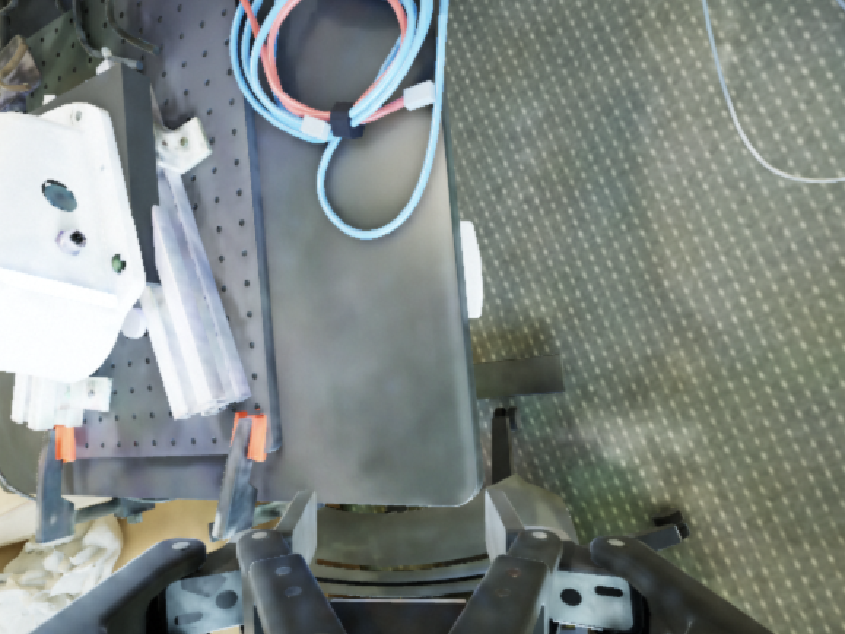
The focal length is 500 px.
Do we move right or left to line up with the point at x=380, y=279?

left

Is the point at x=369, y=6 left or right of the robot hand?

left

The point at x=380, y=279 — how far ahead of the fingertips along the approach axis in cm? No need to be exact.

~19 cm

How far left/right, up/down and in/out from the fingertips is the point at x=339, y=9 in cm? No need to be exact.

5 cm to the left / 31 cm up / 22 cm forward

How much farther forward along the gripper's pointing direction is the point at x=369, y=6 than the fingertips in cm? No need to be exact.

~21 cm

